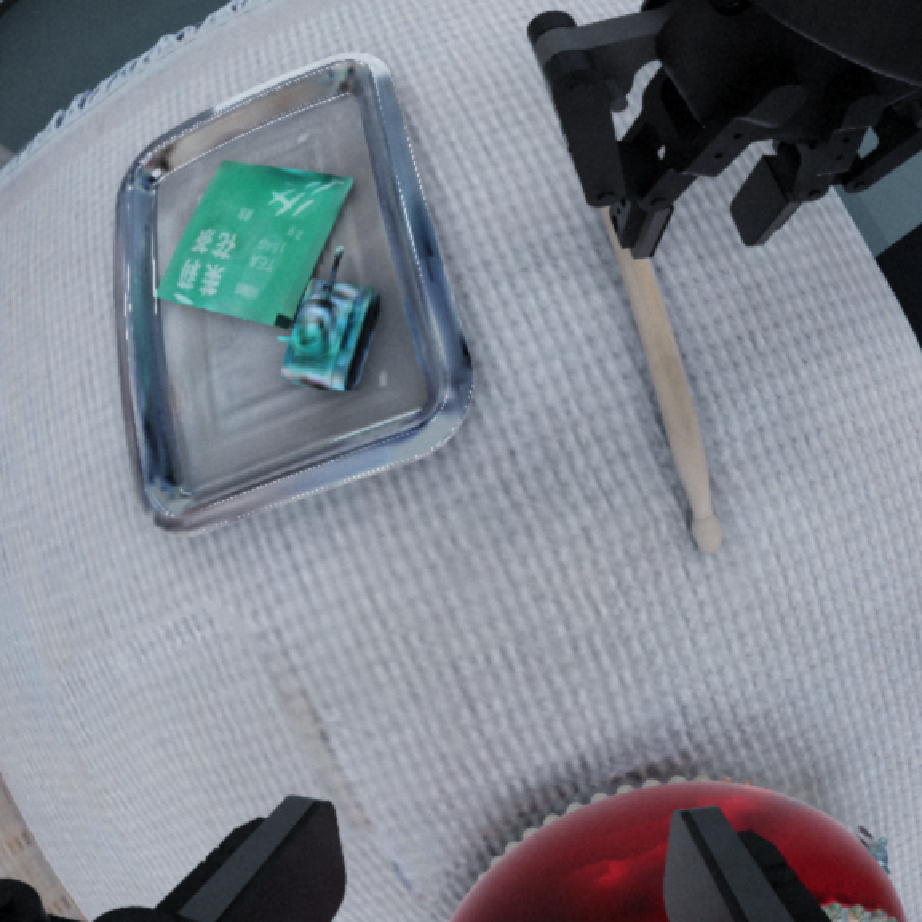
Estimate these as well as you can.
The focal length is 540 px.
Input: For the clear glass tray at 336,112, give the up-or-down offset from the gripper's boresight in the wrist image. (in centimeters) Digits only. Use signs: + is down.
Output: -29.3
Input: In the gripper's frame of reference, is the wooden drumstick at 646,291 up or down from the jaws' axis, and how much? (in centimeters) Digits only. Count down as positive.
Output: -15.9
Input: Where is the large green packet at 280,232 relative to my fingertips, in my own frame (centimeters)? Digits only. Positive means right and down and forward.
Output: -13.0, -20.4, 16.1
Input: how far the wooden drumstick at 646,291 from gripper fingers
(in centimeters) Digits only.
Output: 23.0
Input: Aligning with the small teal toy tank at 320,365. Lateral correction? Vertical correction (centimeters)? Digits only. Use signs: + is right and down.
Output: -9.2, -12.3
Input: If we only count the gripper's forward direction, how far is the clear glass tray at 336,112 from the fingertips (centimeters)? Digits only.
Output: 16.8
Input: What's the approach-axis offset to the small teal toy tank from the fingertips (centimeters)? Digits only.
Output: 14.9
